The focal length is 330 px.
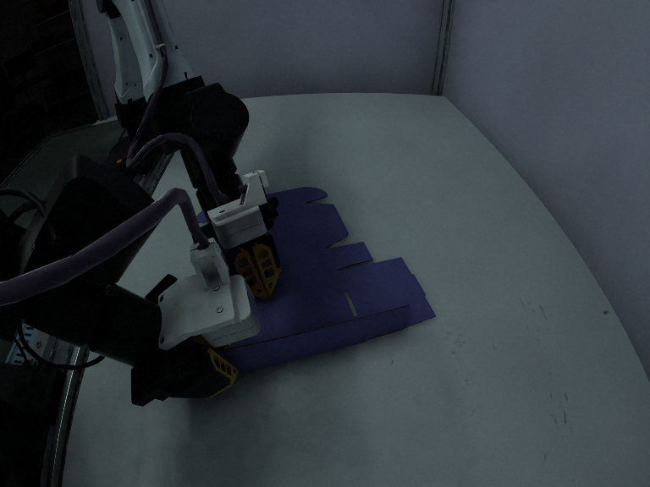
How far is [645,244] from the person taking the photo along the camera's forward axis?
303 mm

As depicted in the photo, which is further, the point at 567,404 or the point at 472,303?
the point at 472,303

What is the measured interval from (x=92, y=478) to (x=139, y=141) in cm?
61.0

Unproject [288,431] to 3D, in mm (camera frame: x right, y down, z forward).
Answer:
(-34, 173, 269)

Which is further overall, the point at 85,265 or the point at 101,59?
the point at 101,59

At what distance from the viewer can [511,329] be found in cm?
33.9

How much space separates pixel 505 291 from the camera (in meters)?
0.379

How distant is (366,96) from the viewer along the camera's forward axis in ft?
2.766

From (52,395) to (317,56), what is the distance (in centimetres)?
94.5

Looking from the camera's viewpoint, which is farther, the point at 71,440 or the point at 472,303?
the point at 472,303

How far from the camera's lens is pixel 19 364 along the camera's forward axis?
0.284 meters

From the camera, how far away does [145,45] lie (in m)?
0.303

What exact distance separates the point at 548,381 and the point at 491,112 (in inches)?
24.22

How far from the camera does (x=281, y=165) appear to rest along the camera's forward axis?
58.3 cm

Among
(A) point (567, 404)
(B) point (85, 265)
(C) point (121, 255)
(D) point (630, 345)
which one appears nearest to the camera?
(B) point (85, 265)

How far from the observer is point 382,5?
2.397 ft

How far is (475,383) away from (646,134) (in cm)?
40.1

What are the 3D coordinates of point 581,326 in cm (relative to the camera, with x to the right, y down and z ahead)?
(33.5, 10.9, 33.2)

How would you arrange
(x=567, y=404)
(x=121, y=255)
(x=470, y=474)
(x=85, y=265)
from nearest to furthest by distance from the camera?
(x=85, y=265) → (x=121, y=255) → (x=470, y=474) → (x=567, y=404)

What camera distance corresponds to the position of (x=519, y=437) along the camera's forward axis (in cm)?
24.8

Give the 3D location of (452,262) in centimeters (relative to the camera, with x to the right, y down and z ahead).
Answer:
(16.8, 2.5, 41.6)

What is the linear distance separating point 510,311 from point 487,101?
21.80 inches

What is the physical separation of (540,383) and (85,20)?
125.8 centimetres
